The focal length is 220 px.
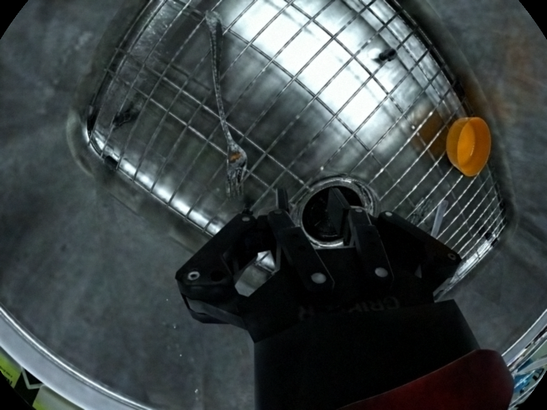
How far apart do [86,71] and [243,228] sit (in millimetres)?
248

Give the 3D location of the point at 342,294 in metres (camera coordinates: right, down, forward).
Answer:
(0.025, 0.033, 0.074)

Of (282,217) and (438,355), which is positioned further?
(282,217)

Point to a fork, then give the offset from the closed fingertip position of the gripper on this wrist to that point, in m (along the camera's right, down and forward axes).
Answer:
[236, 152], offset (-0.060, -0.044, 0.029)

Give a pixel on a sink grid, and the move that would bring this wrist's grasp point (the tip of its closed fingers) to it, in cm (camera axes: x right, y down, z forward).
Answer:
(248, 207), offset (-5.4, 0.8, 7.2)

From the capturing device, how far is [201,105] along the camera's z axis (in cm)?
18.8

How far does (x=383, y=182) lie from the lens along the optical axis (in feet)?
0.851

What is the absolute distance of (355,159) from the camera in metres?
0.246

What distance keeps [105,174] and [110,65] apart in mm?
131

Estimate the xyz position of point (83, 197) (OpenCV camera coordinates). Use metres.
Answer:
(-0.203, -0.008, 0.173)

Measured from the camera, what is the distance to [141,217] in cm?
22.2

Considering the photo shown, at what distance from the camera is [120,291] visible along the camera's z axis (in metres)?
0.147

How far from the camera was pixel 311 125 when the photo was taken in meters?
0.227

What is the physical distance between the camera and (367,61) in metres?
0.189

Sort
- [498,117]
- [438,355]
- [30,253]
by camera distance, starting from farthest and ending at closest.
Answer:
[498,117]
[30,253]
[438,355]

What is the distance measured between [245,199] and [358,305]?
0.208 metres

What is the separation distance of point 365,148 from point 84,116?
1.072ft

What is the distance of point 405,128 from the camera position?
0.225 meters
